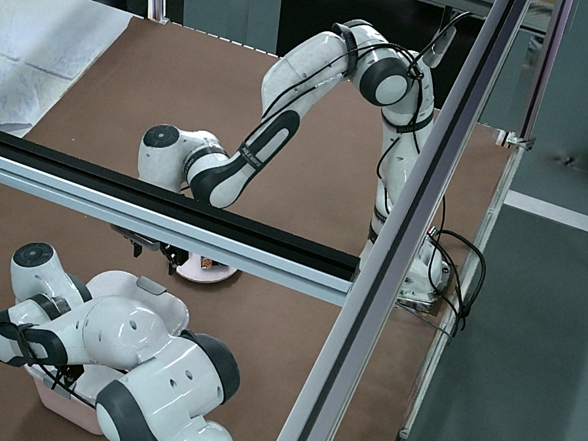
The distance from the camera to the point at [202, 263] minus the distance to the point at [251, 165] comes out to 51 centimeters.
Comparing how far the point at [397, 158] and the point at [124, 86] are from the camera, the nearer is the point at [397, 158].
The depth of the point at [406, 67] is 220 centimeters.
